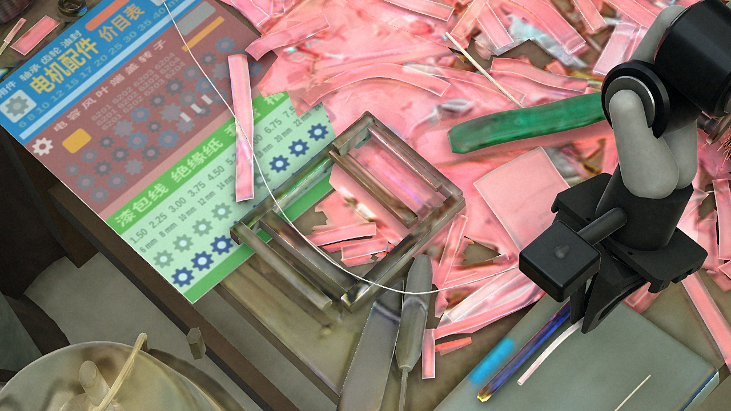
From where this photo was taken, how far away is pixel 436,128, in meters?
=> ~1.66 m
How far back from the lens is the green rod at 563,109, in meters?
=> ~1.63 m
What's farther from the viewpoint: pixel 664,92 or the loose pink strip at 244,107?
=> The loose pink strip at 244,107
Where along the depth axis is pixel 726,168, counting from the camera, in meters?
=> ~1.60 m
